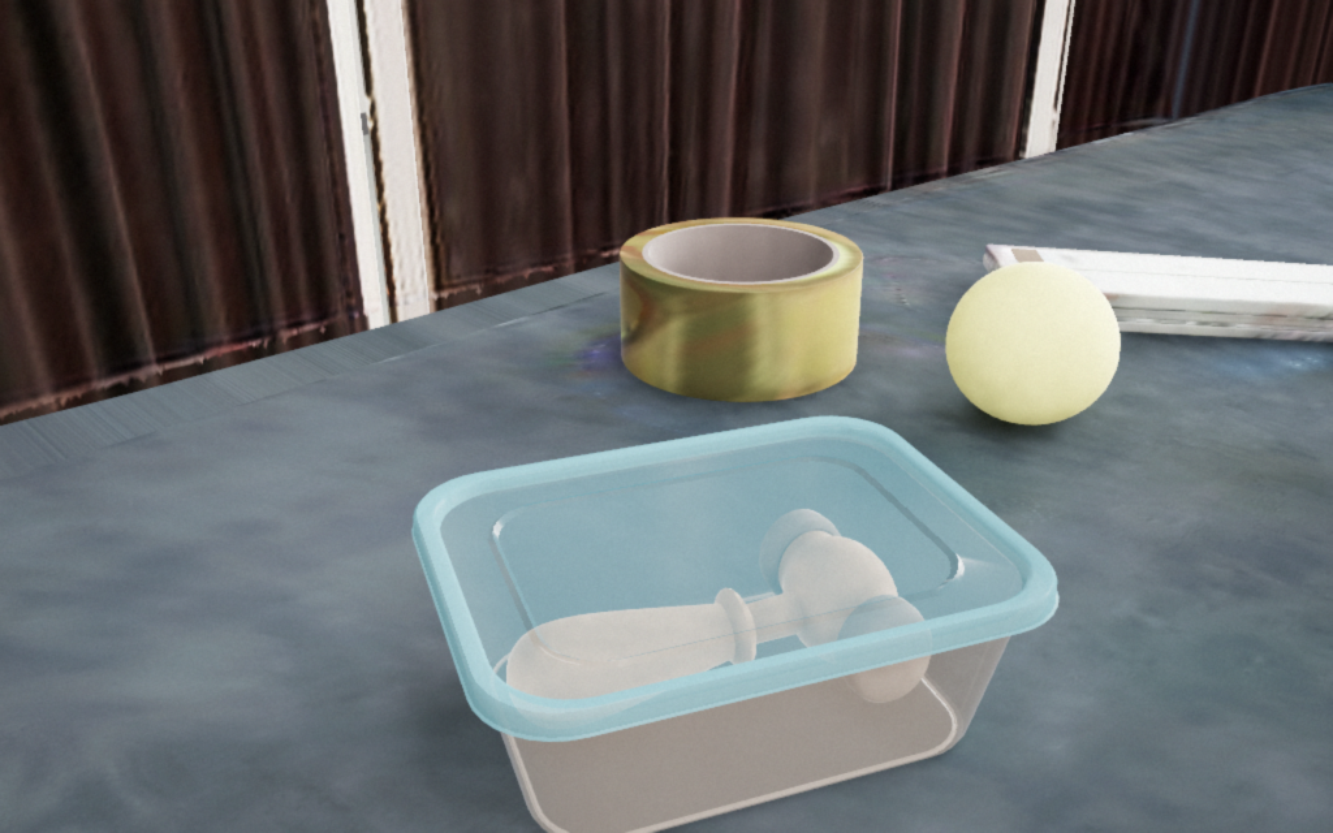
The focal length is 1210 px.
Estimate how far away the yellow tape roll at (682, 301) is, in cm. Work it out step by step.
Physical size ≈ 11.3 cm
Edges: (620, 309), (858, 309)
Size in pixels = 858 - 620 = 238 px
Depth = focal length · physical size / size in pixels = 1210 · 11.3 / 238 = 57.4 cm
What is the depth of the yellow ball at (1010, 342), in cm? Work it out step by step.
Physical size ≈ 7.2 cm
Edges: (946, 342), (1120, 342)
Size in pixels = 1120 - 946 = 174 px
Depth = focal length · physical size / size in pixels = 1210 · 7.2 / 174 = 50.1 cm
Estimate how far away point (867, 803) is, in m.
0.329
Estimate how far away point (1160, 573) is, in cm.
43.2
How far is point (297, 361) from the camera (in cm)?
61.0
